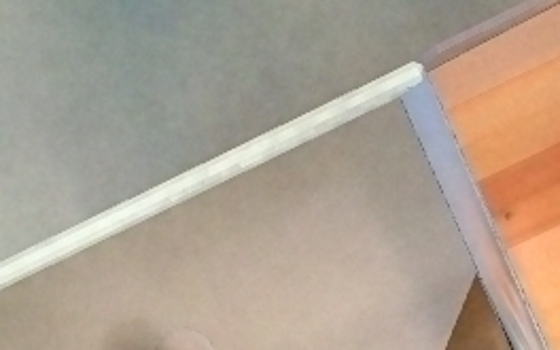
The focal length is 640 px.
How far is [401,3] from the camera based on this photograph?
2.539 ft

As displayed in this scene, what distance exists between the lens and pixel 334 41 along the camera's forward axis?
0.782 m

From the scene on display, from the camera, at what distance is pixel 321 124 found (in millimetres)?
252

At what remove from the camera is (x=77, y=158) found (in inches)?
32.00

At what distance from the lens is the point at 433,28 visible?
2.533 ft

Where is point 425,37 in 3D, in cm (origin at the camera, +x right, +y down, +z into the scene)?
(17.7, -16.2, 77.3)

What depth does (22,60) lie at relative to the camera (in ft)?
2.665

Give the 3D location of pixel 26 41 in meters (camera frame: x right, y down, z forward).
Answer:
(-0.294, -0.152, 0.811)

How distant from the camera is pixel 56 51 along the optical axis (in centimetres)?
80.9

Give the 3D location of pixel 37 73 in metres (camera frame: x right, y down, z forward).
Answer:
(-0.284, -0.116, 0.812)

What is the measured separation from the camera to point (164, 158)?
31.67 inches

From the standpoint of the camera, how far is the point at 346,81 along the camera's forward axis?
0.783 m
